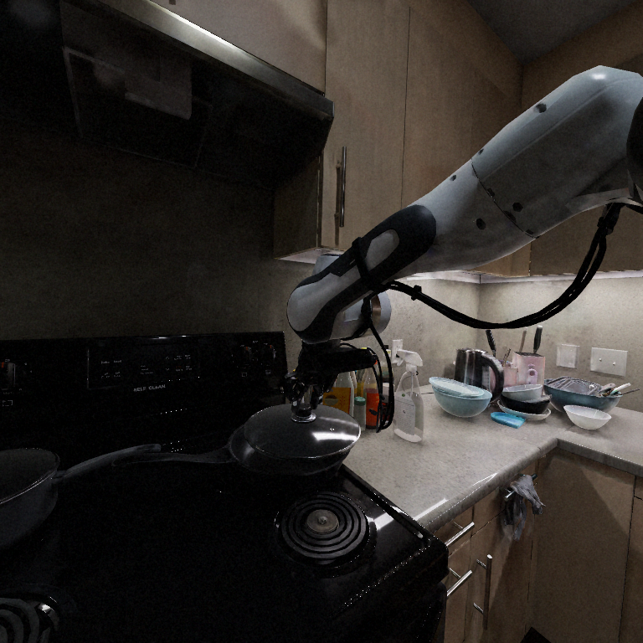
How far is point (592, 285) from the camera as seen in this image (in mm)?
1353

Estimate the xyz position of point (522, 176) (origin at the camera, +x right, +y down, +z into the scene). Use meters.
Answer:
(0.175, -0.126, 0.246)

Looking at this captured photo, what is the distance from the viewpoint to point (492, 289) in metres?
1.72

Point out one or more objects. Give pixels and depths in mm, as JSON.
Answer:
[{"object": "glass lid", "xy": [262, 428], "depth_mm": 615}, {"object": "cabinet door", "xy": [434, 134], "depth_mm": 979}, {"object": "white bowl", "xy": [589, 422], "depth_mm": 1007}]

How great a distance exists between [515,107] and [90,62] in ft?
5.18

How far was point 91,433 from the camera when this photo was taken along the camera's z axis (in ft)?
2.09

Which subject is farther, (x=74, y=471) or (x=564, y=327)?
(x=564, y=327)

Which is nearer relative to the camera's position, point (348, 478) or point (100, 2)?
point (100, 2)

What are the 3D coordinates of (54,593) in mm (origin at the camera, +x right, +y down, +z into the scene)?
(-342, 348, 364)

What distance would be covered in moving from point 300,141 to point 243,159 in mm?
206

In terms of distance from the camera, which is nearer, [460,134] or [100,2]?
[100,2]

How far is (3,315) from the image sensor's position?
0.64m

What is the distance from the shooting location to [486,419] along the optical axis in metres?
1.11

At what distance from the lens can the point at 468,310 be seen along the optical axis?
1.74 m

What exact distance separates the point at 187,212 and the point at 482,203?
81.6cm

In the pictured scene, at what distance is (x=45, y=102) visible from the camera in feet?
2.13

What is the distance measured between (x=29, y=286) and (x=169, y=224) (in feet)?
1.15

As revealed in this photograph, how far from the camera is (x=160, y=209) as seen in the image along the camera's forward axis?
2.620 ft
